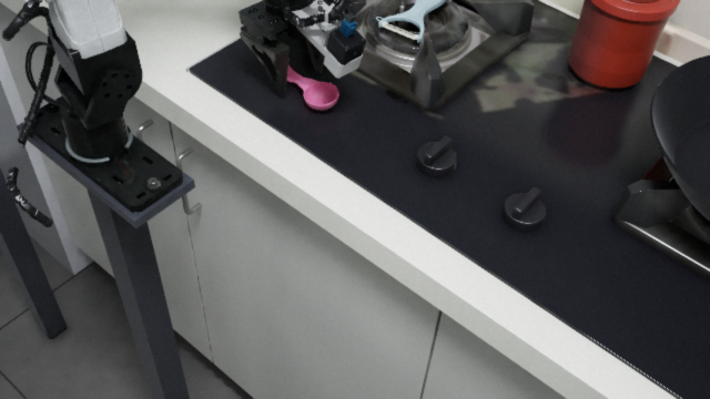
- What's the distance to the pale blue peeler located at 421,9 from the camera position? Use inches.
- ~39.1in.
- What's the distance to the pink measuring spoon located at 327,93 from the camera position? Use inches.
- ~36.3in.
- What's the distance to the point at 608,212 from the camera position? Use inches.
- ~32.6in.
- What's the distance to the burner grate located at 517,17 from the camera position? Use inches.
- ~39.3in.
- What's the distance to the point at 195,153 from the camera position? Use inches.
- ~39.8in.
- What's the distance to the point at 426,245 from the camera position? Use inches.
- ~31.2in.
